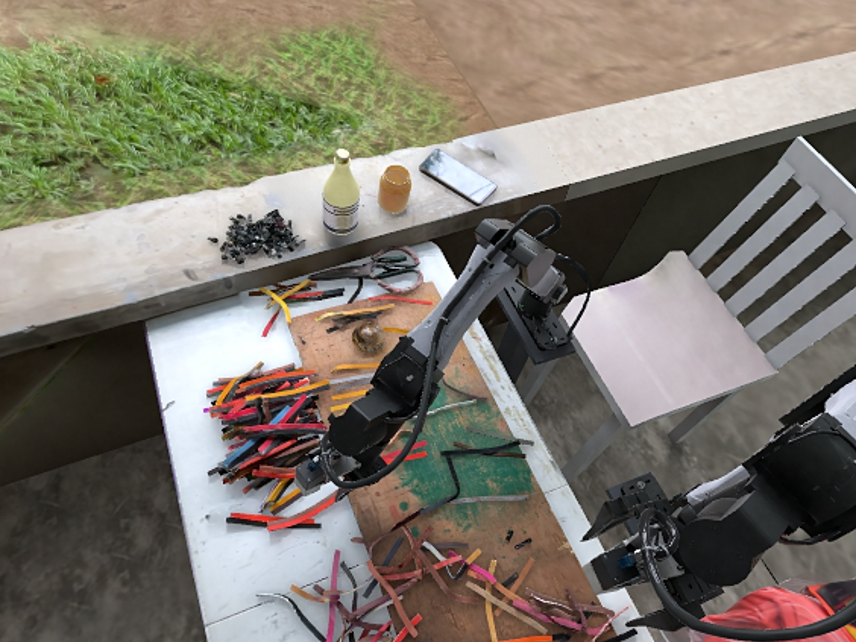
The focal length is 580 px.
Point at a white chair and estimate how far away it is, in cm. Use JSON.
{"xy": [645, 357], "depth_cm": 140.3}
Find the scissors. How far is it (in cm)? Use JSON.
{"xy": [331, 272], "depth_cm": 121.5}
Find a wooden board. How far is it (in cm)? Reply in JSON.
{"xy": [560, 566], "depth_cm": 96.0}
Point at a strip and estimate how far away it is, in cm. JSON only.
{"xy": [270, 503], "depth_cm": 95.0}
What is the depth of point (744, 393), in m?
1.968
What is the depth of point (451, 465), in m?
1.024
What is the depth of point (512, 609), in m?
0.911
